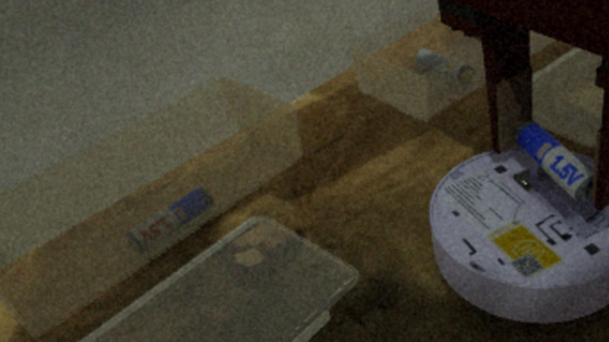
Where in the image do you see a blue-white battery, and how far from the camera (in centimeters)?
(583,181), 24.4 centimeters

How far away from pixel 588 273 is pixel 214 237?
0.207 m

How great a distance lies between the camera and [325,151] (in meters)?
0.406

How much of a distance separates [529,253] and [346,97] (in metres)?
0.235

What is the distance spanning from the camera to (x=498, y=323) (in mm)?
272

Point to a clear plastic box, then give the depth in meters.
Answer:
[133, 217], 0.330 meters

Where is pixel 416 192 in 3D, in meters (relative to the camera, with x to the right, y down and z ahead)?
(0.066, 0.013, 0.354)

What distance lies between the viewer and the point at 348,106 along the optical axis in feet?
1.464

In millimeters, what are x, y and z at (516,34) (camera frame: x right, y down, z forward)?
(93, -60, 255)

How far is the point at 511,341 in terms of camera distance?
0.863 ft

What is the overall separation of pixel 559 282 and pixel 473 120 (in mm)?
183

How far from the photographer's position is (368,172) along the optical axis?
0.378 meters

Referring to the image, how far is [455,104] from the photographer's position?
41.9 cm

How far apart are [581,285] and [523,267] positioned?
0.024m

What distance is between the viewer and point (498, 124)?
27.5cm

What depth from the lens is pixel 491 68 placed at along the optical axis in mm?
258
